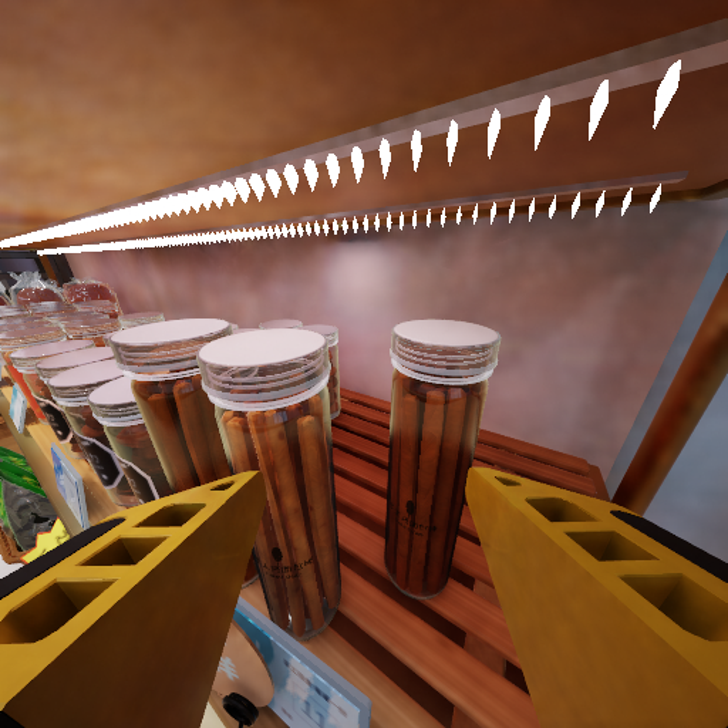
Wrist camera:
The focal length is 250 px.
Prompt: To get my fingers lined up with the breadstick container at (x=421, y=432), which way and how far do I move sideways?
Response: The lateral offset of the breadstick container at (x=421, y=432) from the gripper fingertips is 3.0 centimetres to the right.

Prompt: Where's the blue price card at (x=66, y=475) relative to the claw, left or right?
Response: The lateral correction needed for the blue price card at (x=66, y=475) is to the left.

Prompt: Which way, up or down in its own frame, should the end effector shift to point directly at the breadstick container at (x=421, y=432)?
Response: For pointing at the breadstick container at (x=421, y=432), the required vertical shift in the gripper's own frame is down.

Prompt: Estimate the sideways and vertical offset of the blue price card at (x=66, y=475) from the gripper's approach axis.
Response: The sideways and vertical offset from the gripper's axis to the blue price card at (x=66, y=475) is 30.3 centimetres to the left and 12.9 centimetres down.

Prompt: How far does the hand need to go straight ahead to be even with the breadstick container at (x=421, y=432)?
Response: In the pointing direction, the distance still to close between the jaws and the breadstick container at (x=421, y=432) is 4.1 centimetres.

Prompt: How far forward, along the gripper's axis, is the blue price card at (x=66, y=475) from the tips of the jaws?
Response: The gripper's remaining advance to be level with the blue price card at (x=66, y=475) is 12.8 centimetres.

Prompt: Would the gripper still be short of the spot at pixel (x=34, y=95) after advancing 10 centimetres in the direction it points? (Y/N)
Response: N

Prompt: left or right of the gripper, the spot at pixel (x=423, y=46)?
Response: With respect to the fingers, the spot at pixel (x=423, y=46) is located on the right.

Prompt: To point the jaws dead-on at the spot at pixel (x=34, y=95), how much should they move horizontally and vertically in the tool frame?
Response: The sideways and vertical offset from the gripper's axis to the spot at pixel (x=34, y=95) is 12.1 centimetres to the left and 12.9 centimetres up.

